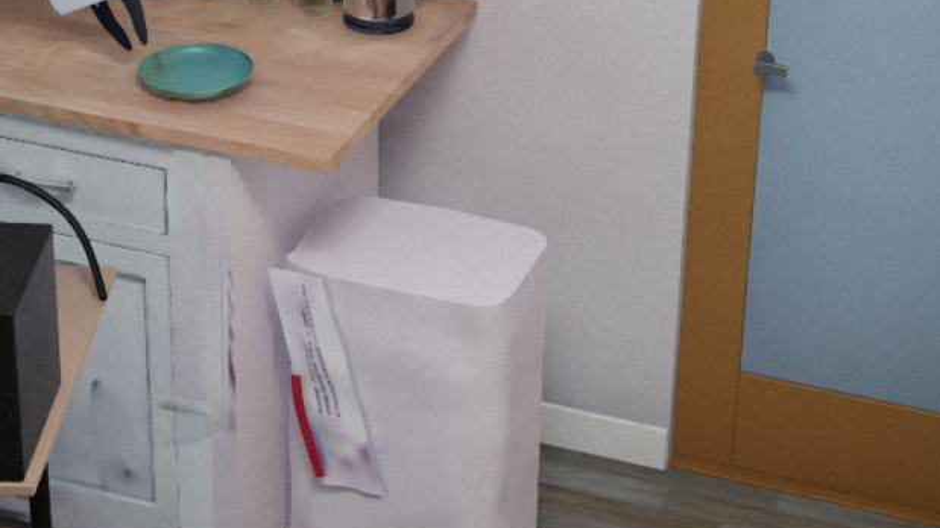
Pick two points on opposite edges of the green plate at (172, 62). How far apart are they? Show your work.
Physical span ~ 18.7 cm
Edge pixels: (138, 70), (253, 70)
Span in the image = 253 - 138 = 115 px
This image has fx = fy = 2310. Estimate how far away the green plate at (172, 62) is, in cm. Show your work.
Distance from the camera = focal length * physical span / span in the image = 2310 * 18.7 / 115 = 375.6 cm
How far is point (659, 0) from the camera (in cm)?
405.4
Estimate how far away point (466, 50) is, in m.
4.216
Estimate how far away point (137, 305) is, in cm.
386.4
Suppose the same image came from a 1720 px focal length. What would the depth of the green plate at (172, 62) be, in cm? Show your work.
Distance from the camera = focal length * physical span / span in the image = 1720 * 18.7 / 115 = 279.7 cm
